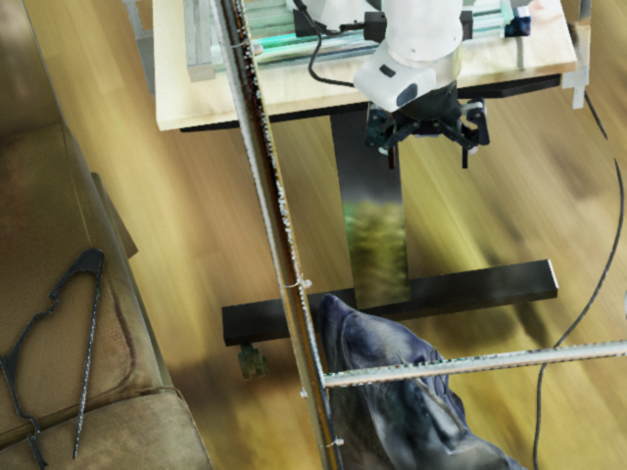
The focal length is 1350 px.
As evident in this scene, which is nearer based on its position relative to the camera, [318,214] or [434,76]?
[434,76]

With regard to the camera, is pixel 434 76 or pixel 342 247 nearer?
pixel 434 76

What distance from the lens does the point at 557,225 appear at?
267.6cm

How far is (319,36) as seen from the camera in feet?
5.76

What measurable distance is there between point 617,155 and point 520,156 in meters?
0.20

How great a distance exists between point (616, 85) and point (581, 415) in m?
0.79

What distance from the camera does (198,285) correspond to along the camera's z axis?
8.864 feet

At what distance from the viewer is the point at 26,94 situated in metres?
2.34

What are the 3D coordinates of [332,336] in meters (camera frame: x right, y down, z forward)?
(0.025, 0.132, 1.756)

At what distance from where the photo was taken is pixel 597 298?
2567 millimetres

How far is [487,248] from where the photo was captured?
2.67m

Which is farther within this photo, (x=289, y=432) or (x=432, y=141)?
(x=432, y=141)

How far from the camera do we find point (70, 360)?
205.7 centimetres

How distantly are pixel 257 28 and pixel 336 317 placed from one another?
0.53 metres

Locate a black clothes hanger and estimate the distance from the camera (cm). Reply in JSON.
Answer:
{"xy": [96, 256], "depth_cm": 215.1}

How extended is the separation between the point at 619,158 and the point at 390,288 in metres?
0.64

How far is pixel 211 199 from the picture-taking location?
2829mm

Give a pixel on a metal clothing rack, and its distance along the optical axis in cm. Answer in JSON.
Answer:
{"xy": [249, 111], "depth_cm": 111.7}

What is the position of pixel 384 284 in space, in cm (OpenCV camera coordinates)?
(12.7, 8.9, 242.0)
